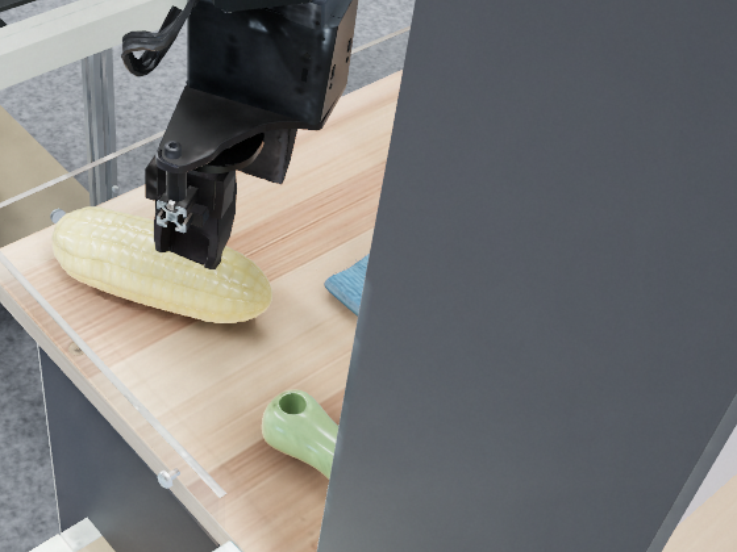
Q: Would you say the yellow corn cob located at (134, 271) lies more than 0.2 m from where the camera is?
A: yes
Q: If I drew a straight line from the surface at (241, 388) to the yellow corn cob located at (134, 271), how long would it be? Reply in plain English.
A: Somewhere around 0.060 m.
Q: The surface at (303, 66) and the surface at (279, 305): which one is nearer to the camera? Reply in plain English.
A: The nearer one is the surface at (303, 66).
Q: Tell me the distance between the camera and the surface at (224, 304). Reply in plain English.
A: It's about 0.439 m away.
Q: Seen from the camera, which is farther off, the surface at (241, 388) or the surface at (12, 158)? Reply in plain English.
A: That's the surface at (12, 158).
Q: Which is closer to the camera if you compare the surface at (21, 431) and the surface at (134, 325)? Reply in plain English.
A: Pretty sure it's the surface at (134, 325).
